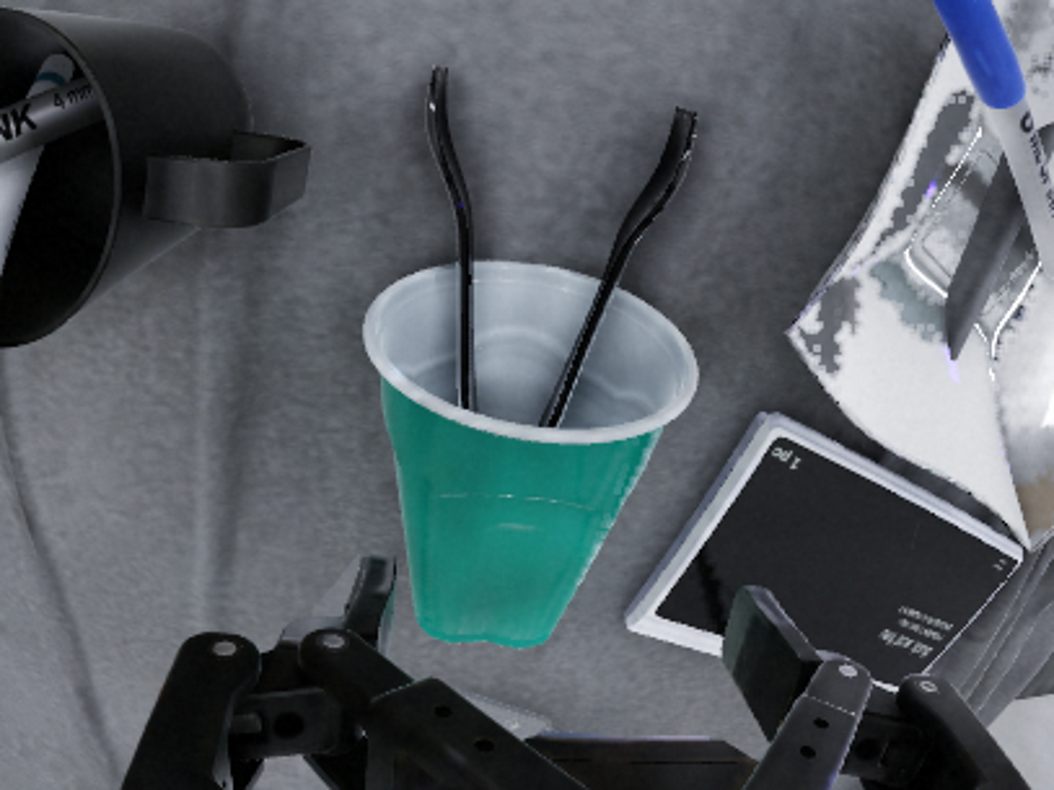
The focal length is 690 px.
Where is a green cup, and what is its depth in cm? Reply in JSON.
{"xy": [524, 508], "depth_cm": 18.7}
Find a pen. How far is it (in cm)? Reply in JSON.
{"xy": [1039, 182], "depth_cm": 15.1}
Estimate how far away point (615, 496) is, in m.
0.192
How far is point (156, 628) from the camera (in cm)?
33.9
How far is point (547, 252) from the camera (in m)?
0.226
